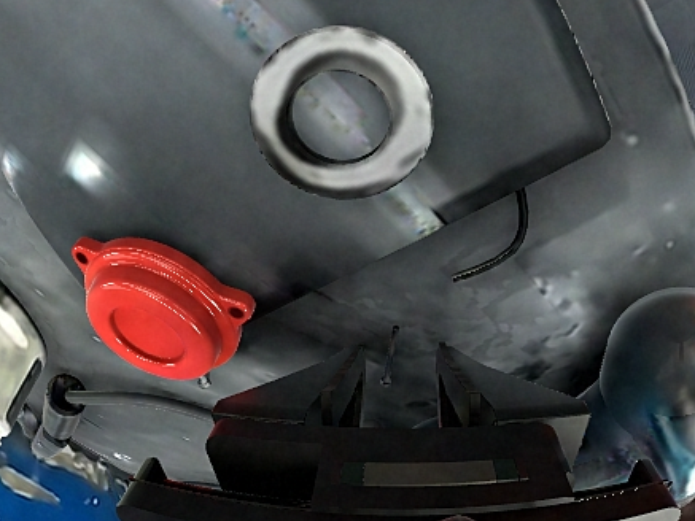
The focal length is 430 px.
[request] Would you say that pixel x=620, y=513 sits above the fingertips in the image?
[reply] No.
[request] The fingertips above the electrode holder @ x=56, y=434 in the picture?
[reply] Yes.
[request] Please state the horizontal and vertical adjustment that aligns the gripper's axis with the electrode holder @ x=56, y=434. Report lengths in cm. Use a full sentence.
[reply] To face the electrode holder @ x=56, y=434 head-on, the hand should translate 23.8 cm left and 10.0 cm down.
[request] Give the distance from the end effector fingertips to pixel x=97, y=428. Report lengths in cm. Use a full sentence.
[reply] From the fingertips, the distance to pixel x=97, y=428 comes to 27.0 cm.
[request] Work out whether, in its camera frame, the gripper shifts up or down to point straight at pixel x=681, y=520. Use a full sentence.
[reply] Seen from the hand camera, aiming at pixel x=681, y=520 calls for a shift down.
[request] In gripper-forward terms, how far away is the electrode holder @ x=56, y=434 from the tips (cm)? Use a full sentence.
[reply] The approach-axis offset between the TCP and the electrode holder @ x=56, y=434 is 1.6 cm.
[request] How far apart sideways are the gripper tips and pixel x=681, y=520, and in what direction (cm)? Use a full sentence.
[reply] In the left-right direction, pixel x=681, y=520 is displaced from the claw by 29.4 cm right.
